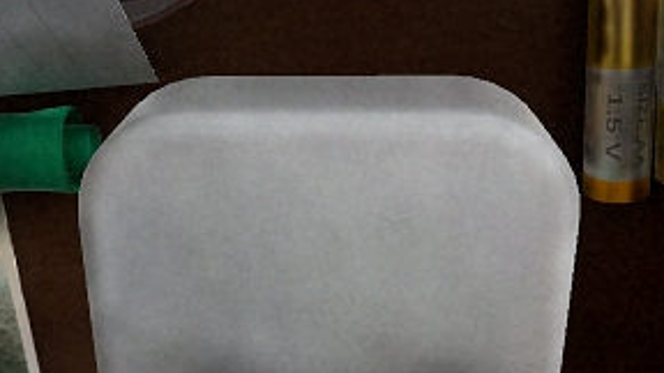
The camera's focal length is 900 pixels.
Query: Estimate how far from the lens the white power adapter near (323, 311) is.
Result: About 4.3 inches.
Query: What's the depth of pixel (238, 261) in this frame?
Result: About 4.2 inches.
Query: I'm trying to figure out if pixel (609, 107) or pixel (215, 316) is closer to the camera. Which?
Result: Pixel (215, 316).
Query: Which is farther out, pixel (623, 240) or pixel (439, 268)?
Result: Pixel (623, 240).
